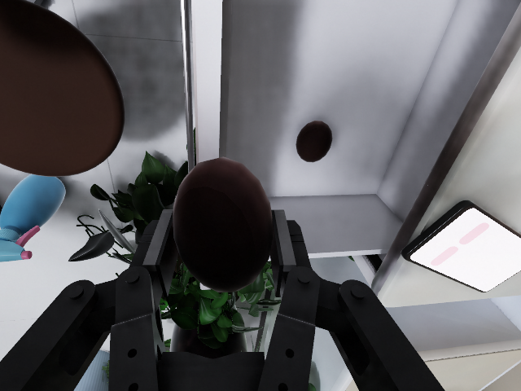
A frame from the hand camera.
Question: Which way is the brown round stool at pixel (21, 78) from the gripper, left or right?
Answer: Left

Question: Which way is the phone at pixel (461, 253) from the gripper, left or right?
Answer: Right

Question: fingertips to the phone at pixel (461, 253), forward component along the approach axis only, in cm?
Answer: 9 cm

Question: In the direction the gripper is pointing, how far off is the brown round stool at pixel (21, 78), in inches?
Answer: 10 in

